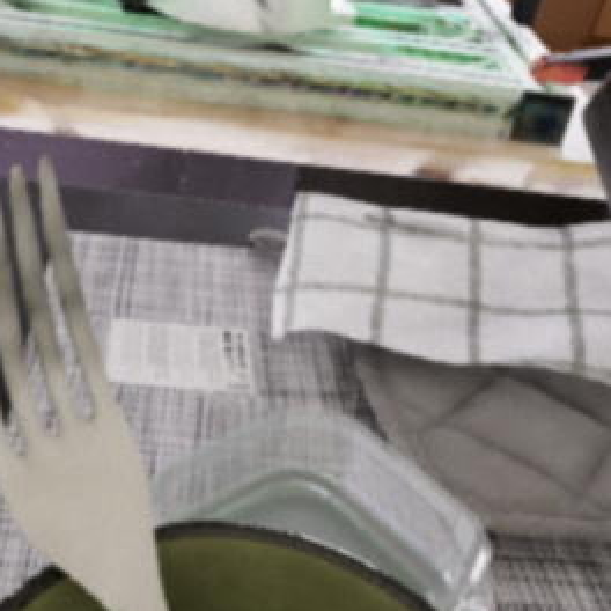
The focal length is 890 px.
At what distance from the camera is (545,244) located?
1.305 feet

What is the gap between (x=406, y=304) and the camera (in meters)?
0.371

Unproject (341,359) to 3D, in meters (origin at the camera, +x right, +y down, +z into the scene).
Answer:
(0.015, 0.024, 0.392)

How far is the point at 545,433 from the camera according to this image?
34.8 cm

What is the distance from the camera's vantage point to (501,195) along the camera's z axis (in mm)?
706

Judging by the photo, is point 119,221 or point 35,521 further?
point 119,221

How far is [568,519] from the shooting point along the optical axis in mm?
314

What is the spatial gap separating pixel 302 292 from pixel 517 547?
130mm

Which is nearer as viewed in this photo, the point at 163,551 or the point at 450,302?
the point at 163,551

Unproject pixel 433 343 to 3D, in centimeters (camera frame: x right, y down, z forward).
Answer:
(5.0, 1.5, 35.9)

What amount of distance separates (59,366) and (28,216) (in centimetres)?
2.7

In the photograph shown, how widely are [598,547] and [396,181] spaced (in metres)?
0.418

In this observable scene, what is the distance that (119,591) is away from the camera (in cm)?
13.7

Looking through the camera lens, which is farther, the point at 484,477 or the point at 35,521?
the point at 484,477

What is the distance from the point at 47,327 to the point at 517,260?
0.957 ft

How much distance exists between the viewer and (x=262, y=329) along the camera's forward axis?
40.1 cm

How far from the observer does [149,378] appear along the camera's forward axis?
357 mm

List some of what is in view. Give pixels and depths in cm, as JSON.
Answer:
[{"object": "silver fork", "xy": [84, 535], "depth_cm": 13.7}]
